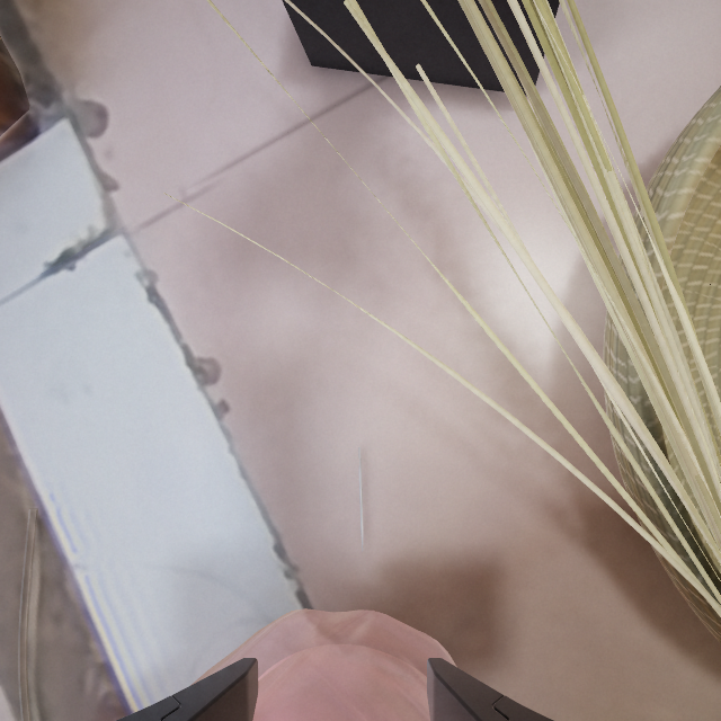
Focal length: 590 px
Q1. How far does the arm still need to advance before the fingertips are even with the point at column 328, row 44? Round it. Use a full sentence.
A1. Along the tool axis, the point at column 328, row 44 sits beyond the tool tip by 21 cm.

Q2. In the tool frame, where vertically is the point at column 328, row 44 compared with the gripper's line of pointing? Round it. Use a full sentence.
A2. In the wrist camera image, the vertical offset of the point at column 328, row 44 from the gripper's pointing line is 25 cm up.

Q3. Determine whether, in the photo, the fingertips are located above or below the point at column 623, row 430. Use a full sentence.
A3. The fingertips appear below the point at column 623, row 430 in the photo.

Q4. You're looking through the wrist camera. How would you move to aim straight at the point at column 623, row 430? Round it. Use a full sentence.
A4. To center the point at column 623, row 430 on the tool axis, the gripper moves 12 cm right and 4 cm up.

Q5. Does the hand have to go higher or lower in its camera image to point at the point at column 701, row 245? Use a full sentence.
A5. In the camera picture, the jaws need to travel toward the point at column 701, row 245 by going up.

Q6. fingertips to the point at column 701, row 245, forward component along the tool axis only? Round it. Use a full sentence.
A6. Depth-wise, along the approach, the point at column 701, row 245 lies in front of the fingers by 16 cm.

